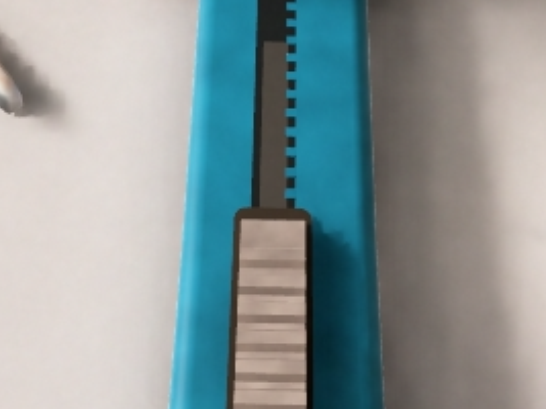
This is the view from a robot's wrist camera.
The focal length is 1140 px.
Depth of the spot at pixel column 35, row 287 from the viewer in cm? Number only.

13.9

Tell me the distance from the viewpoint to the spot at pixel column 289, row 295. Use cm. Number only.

12.4

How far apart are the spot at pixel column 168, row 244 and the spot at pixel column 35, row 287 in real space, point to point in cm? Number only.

1.7

